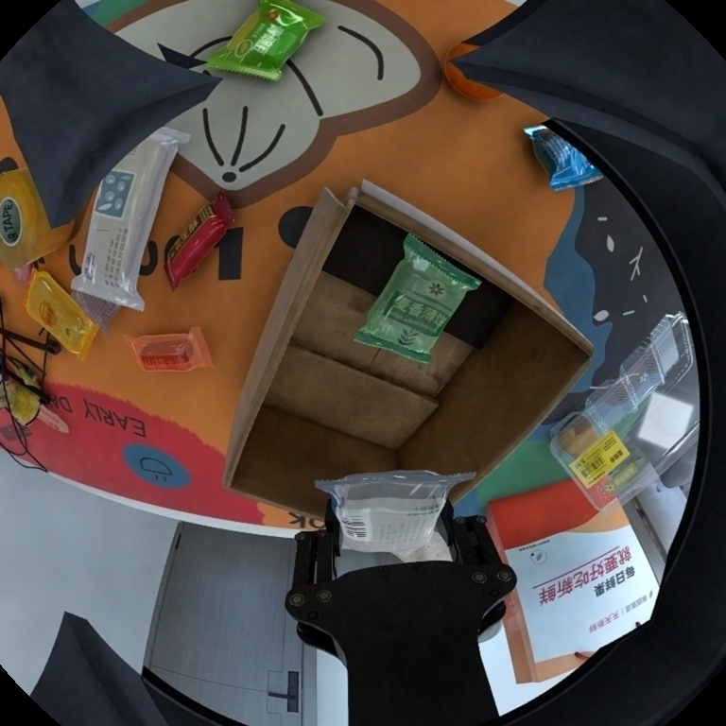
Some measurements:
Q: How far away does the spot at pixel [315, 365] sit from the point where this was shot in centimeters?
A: 24.3
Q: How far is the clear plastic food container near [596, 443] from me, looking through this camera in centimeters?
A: 26.1
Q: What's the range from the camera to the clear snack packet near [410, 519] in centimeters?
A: 14.0
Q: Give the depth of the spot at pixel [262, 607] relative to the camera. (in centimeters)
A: 129.6
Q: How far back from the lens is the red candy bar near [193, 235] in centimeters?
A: 17.5
